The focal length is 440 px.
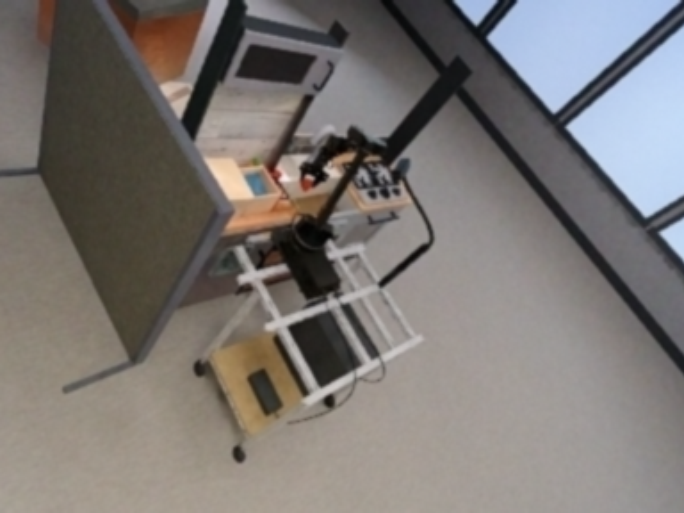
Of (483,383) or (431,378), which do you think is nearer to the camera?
(431,378)

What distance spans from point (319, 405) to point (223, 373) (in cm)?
48.6

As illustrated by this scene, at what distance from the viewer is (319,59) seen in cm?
116.0

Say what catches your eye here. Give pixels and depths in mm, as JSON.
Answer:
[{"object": "wooden drawer", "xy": [269, 179], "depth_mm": 1358}, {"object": "microwave door", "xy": [268, 63], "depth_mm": 1078}]

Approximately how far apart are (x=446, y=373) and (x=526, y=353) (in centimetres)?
76.9

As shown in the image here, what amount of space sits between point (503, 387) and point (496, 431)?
29.4cm

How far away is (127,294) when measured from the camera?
1.325 meters

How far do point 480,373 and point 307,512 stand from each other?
4.119 feet

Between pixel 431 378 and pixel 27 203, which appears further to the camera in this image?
pixel 431 378

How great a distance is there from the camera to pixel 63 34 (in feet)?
3.962

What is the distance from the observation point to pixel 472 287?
2800 mm

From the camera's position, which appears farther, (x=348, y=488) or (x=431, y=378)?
(x=431, y=378)

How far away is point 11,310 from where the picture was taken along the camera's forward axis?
4.353 ft

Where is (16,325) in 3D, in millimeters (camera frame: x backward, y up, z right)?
(-1314, -208, -981)

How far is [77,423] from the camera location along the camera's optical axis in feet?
4.137

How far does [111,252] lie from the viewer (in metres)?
1.333

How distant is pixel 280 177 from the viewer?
1503 millimetres

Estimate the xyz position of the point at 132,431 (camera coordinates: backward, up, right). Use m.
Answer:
(-1.326, -0.532, -0.633)
